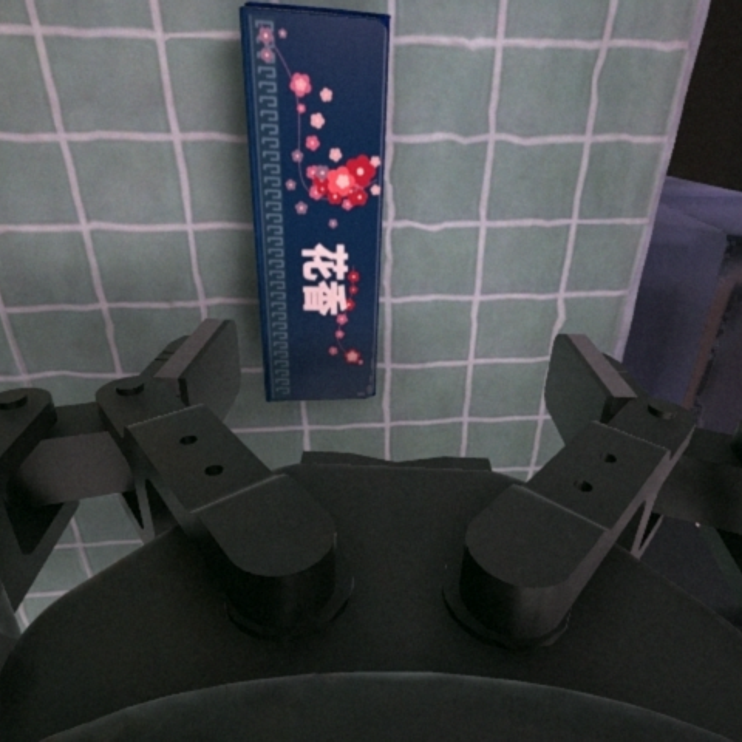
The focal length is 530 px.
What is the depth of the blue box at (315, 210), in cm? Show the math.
True span ≈ 16.0 cm
Opposite edges: (315, 6), (315, 400)
Span in the image = 400 - 6 = 394 px
Depth = focal length · true span / span in the image = 530 · 16.0 / 394 = 21.5 cm
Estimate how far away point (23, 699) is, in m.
0.050
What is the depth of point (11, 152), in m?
0.233
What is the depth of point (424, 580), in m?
0.064
